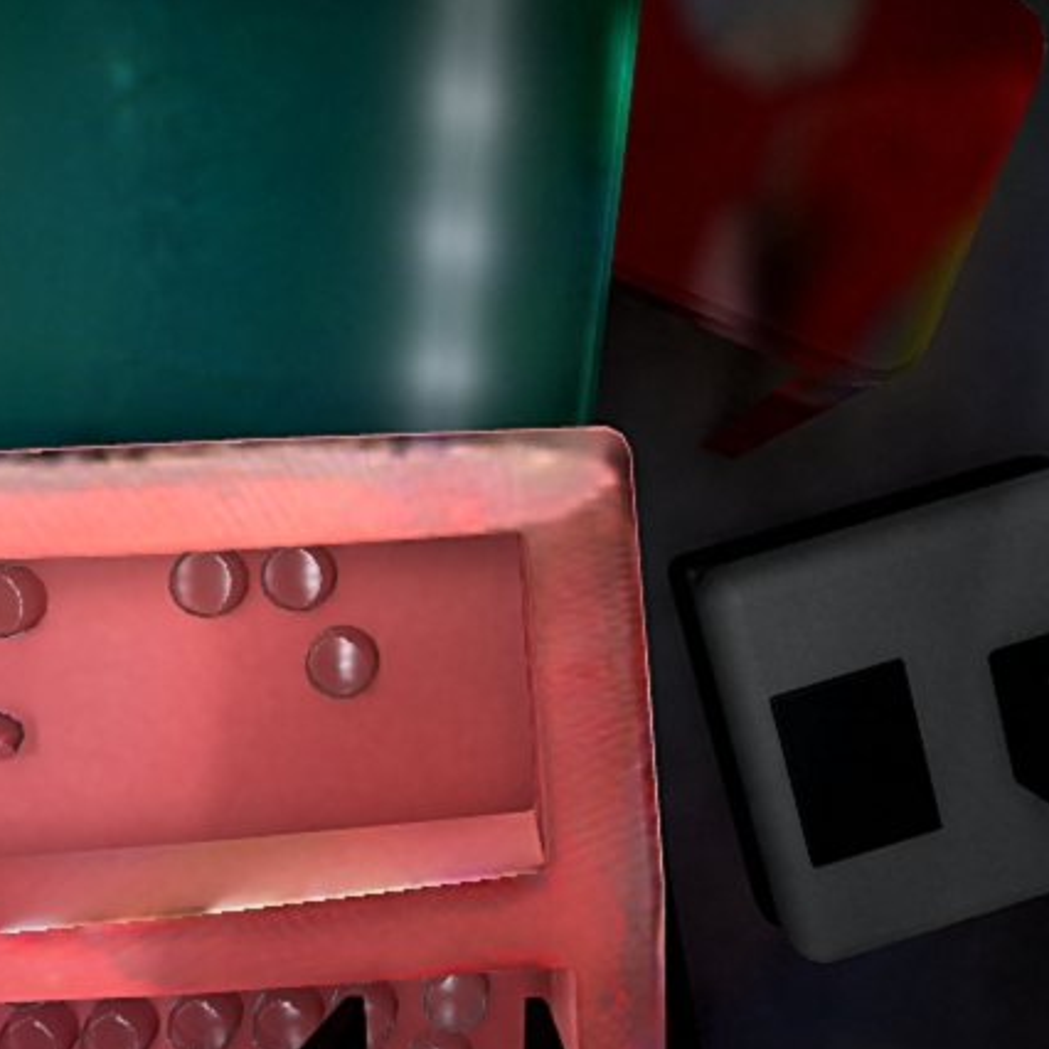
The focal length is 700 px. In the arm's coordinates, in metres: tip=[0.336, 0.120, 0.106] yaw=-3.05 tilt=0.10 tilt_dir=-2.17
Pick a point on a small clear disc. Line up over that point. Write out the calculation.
Small clear disc: pixel (343, 668)
Spot straight below the gripper: (451, 963)
Gap right in the image ≈ -0.021 m
Gap up in the image ≈ 0.049 m
Image right, in the arm's axes = (cos(yaw), sin(yaw)) = (cos(-3.05), sin(-3.05)) = (-0.996, -0.091)
Image up, in the arm's axes = (-sin(yaw), cos(yaw)) = (0.091, -0.996)
Move = gap right · image right + gap up · image up = -0.021 · (-0.996, -0.091) + 0.049 · (0.091, -0.996) = (0.025, -0.047) m
New position = tip + move = (0.336, 0.120) + (0.025, -0.047) = (0.361, 0.073) m
Distance to move = √(0.025² + (-0.047)²) = 0.053 m
Lined up before the move (within 0.02 m)? 0.053 ≥ 0.02, so no
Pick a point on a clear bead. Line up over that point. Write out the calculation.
Clear bead: pixel (296, 567)
Spot straight below the gripper: (451, 963)
Gap right in the image ≈ -0.030 m
Gap up in the image ≈ 0.070 m
Image right, in the arm's axes = (cos(yaw), sin(yaw)) = (cos(-3.05), sin(-3.05)) = (-0.996, -0.091)
Image up, in the arm's axes = (-sin(yaw), cos(yaw)) = (0.091, -0.996)
Move = gap right · image right + gap up · image up = -0.030 · (-0.996, -0.091) + 0.070 · (0.091, -0.996) = (0.036, -0.067) m
New position = tip + move = (0.336, 0.120) + (0.036, -0.067) = (0.372, 0.053) m
Distance to move = √(0.036² + (-0.067)²) = 0.076 m
Lined up before the move (within 0.02 m)? 0.076 ≥ 0.02, so no
